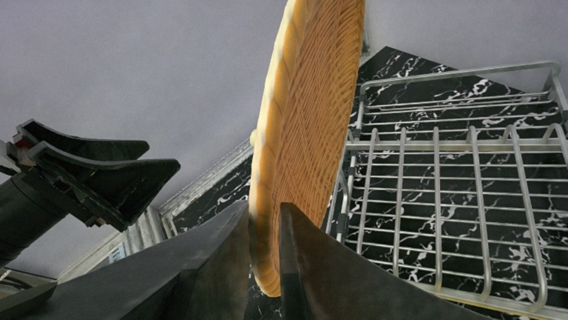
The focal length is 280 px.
Q1. Can you tell if point (x=435, y=210) is more than 10 cm away from the camera?
A1. Yes

Q2. Can you tell if the silver metal dish rack near (x=518, y=306) is more than 8.2 cm away from the camera?
A2. Yes

Q3. Can you tell if point (x=446, y=32) is more than 30 cm away from the camera?
A3. Yes

Q4. Can you tell if point (x=81, y=23) is more than 90 cm away from the camera?
A4. No

Q5. Can you tell if point (x=186, y=310) is more than 1 cm away from the camera?
A5. Yes

